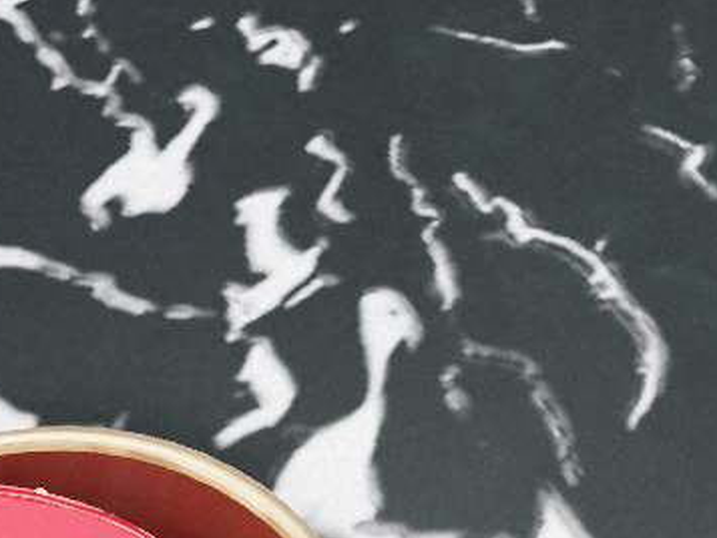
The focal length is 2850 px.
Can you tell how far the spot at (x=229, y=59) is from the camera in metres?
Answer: 0.344 metres
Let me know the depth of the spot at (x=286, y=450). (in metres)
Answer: 0.306 metres
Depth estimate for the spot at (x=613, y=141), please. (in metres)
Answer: 0.339 metres
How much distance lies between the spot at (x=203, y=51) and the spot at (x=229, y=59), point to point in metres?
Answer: 0.003 metres
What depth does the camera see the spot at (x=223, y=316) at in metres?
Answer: 0.318 metres
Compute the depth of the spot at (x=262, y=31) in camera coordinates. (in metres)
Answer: 0.347 metres
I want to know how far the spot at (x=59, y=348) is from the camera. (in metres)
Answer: 0.314 metres
